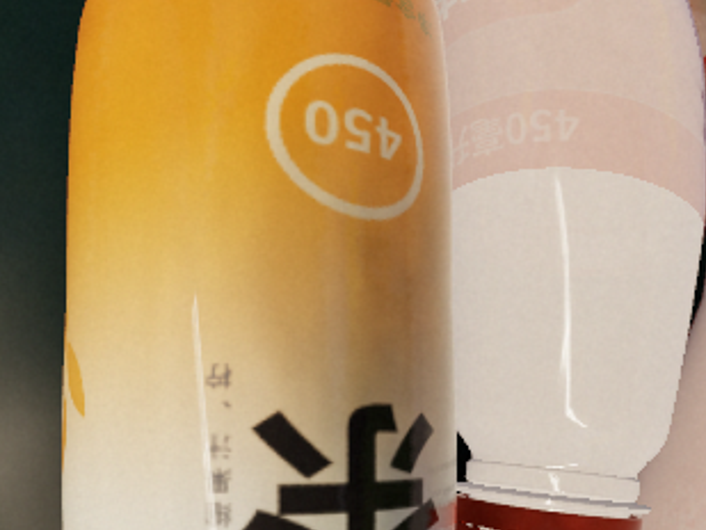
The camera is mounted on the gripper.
Depth of the milk tea plastic bottle near (250, 524) from the viewer? Round it.

About 0.05 m.

Please report the distance between the lens and the surface at (353, 108). Round it.

Somewhere near 0.07 m.

How far is the surface at (167, 428) from where the picture was taken? Round it.

Looks like 0.06 m.

